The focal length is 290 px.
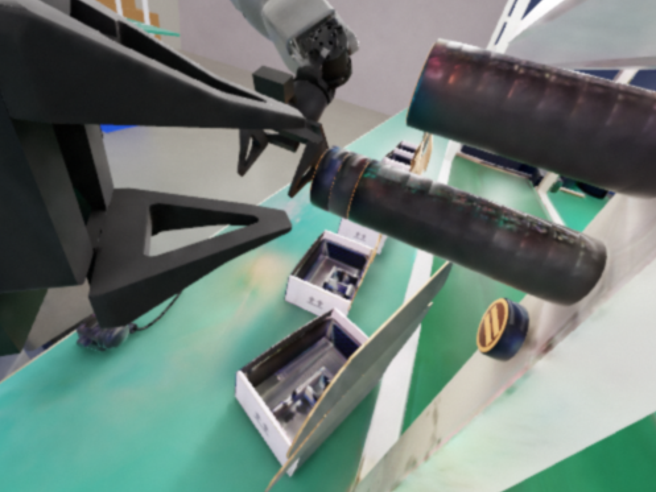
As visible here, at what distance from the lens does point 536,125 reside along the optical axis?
88 mm

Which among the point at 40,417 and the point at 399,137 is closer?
the point at 40,417

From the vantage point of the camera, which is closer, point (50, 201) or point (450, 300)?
point (50, 201)

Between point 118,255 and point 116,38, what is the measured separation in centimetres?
6.9

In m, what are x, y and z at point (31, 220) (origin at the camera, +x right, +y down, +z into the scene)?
(-0.075, -0.006, 0.072)

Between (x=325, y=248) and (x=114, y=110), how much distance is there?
0.571 m

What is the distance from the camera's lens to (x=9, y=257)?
75 mm

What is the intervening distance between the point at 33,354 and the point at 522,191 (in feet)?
5.685

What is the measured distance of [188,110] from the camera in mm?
78

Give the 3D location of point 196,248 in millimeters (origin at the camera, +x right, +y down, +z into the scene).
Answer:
(-51, 1, 110)

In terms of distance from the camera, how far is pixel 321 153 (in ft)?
1.292

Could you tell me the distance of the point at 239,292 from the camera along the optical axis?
0.512 m

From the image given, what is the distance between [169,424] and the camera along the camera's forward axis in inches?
13.20

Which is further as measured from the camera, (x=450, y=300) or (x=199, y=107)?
(x=450, y=300)

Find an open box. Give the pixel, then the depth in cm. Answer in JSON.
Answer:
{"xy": [314, 294], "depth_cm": 48.6}

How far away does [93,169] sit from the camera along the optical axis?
0.107 meters

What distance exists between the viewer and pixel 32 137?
0.065 metres

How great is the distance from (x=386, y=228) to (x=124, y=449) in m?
0.380
